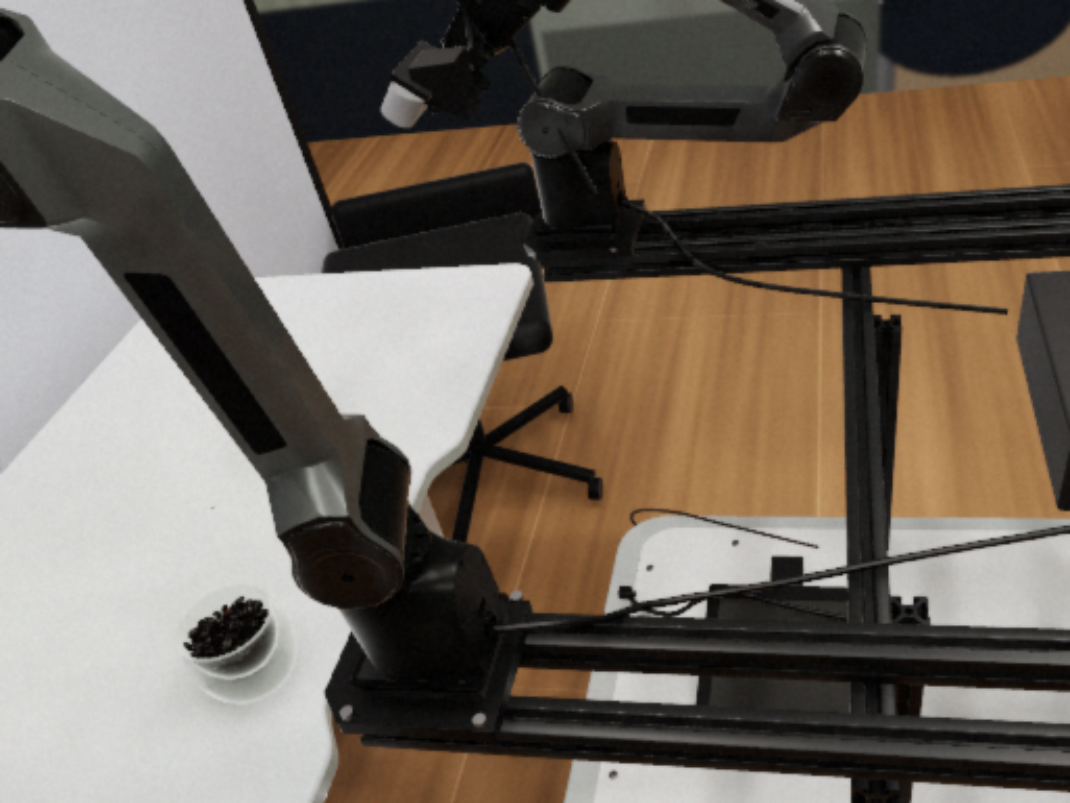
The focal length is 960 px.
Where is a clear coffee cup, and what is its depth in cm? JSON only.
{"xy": [242, 678], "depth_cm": 83.8}
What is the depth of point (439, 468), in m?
1.111
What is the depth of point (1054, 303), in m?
0.805
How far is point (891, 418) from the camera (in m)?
1.066
